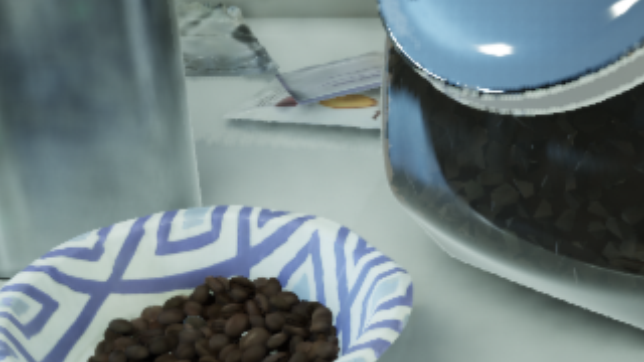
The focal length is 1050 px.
**How much is the distance from the packets located at (367, 101) to the bowl located at (333, 264)?
A) 63.5 cm B) 31.7 cm C) 44.9 cm D) 22.4 cm**
D

**Is the spot at (496, 310) further away from the camera than the packets located at (367, 101)?
A) Yes B) No**
B

**Find the distance between the bowl located at (333, 264) and the camera.
A) 40.0 cm B) 26.2 cm**
A

**Range to the spot at (316, 360)?
A) 18.1 cm B) 37.3 cm C) 8.8 cm D) 4.3 cm**
B

**Give the depth of the spot at (510, 342) relative to the camera.
A) 66.9 cm B) 112.7 cm C) 39.7 cm**
C

